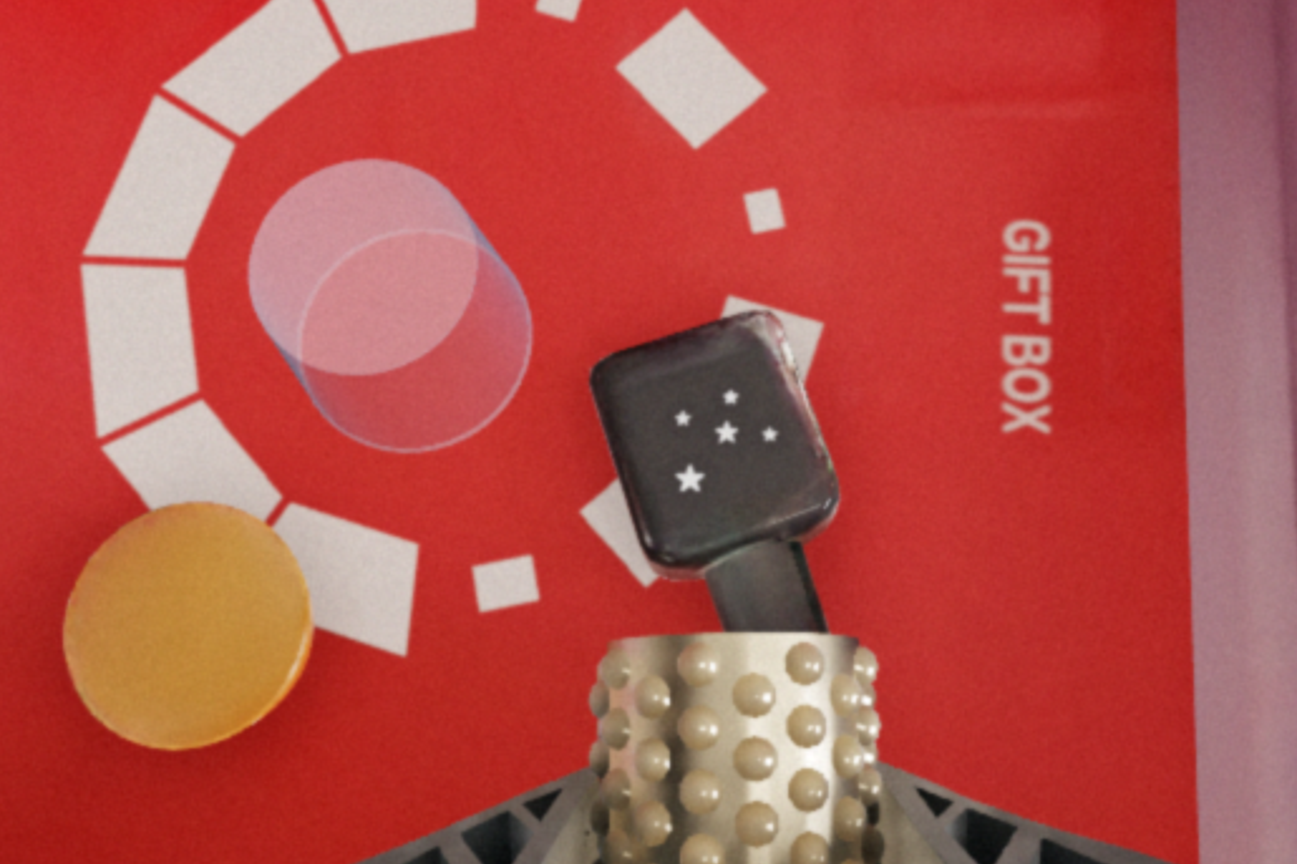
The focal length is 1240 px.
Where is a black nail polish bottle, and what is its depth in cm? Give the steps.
Location: (691, 394)
Endpoints: (632, 521), (830, 458)
Span in the image = √((830 − 632)² + (521 − 458)²) = 208 px
Real span ≈ 3.3 cm
Distance from the camera = focal length × real span / span in the image = 1240 × 3.3 / 208 = 19.7 cm
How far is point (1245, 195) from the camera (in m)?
0.233
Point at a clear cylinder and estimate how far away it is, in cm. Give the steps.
Location: (411, 290)
Endpoints: (307, 179), (475, 432)
Span in the image = √((475 − 307)² + (432 − 179)²) = 304 px
Real span ≈ 5.0 cm
Distance from the camera = focal length × real span / span in the image = 1240 × 5.0 / 304 = 20.4 cm
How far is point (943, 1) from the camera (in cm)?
23.7
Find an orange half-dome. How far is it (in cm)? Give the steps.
Location: (154, 618)
Endpoints: (73, 681), (299, 568)
Span in the image = √((299 − 73)² + (681 − 568)²) = 253 px
Real span ≈ 4.0 cm
Distance from the camera = focal length × real span / span in the image = 1240 × 4.0 / 253 = 19.6 cm
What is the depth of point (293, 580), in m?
0.200
